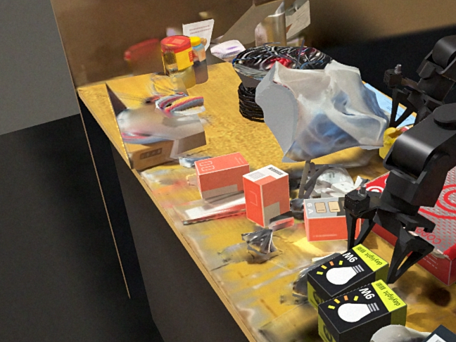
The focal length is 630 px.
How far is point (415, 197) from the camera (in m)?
0.846
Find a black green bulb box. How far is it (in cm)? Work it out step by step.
Position in the image: (371, 311)
Opposite edges: (321, 337), (403, 301)
Apparent size = √((403 − 321)² + (337 − 301)²) = 90 px
Actual size ≈ 12.2 cm
Distance from the camera = focal length × actual size / apparent size = 630 × 12.2 / 90 = 85.4 cm
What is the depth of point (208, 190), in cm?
114.8
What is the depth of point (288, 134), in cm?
118.4
